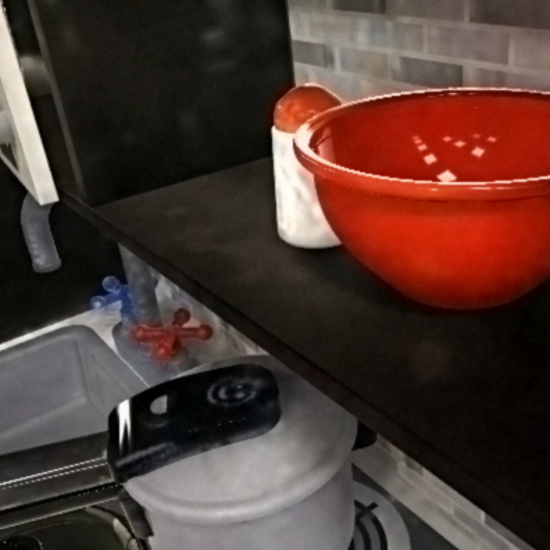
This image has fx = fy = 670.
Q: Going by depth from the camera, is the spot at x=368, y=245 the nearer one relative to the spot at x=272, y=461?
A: yes
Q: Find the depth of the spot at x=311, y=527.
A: about 33.7 cm
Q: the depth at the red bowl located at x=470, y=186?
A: about 16.1 cm
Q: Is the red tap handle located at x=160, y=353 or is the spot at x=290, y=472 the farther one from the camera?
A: the red tap handle located at x=160, y=353
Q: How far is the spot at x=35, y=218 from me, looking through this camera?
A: about 51.6 cm
